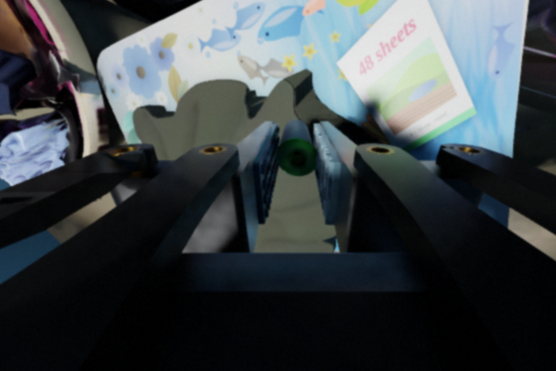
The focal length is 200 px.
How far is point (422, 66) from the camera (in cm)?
22.6
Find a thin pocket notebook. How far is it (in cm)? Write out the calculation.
Position in the image: (428, 102)
Opposite edges: (377, 21), (440, 133)
Size in the image = √((440 − 377)² + (133 − 21)²) = 129 px
Actual size ≈ 14.7 cm
Depth = focal length × actual size ÷ size in the image = 200 × 14.7 ÷ 129 = 22.8 cm
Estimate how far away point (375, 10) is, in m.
0.226
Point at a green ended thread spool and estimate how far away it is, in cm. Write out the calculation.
Position in the image: (291, 145)
Opposite edges: (278, 147), (314, 147)
Size in the image = 314 − 278 = 36 px
Actual size ≈ 1.7 cm
Depth = focal length × actual size ÷ size in the image = 200 × 1.7 ÷ 36 = 9.4 cm
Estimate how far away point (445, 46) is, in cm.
21.5
